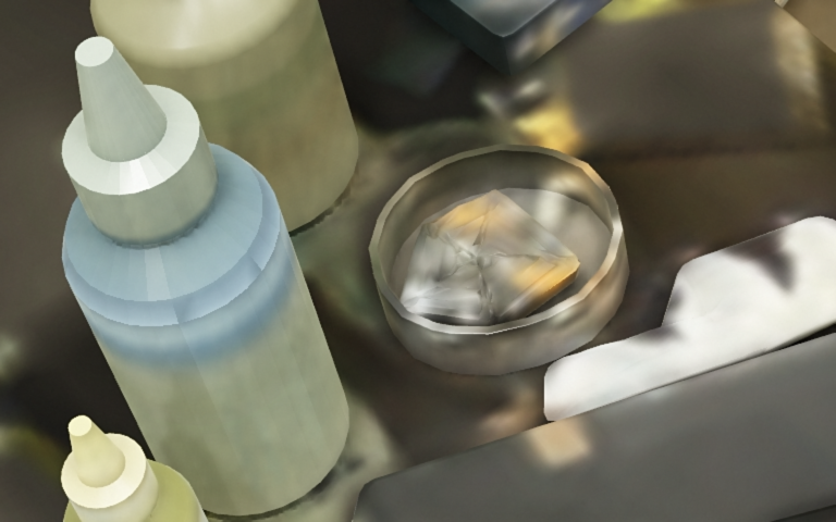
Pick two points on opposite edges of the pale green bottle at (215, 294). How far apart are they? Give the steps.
Actual size ≈ 6.4 cm
Endpoints: (98, 341), (299, 262)
Size in pixels = √((299 - 98)² + (341 - 262)²) = 216 px
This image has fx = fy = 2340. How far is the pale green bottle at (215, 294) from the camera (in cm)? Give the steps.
Depth = focal length · actual size / size in pixels = 2340 · 6.4 / 216 = 69.3 cm
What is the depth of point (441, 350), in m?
0.770
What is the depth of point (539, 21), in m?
0.843
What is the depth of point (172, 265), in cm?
66.3
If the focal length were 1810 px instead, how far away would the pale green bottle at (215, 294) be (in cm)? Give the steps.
Depth = focal length · actual size / size in pixels = 1810 · 6.4 / 216 = 53.6 cm
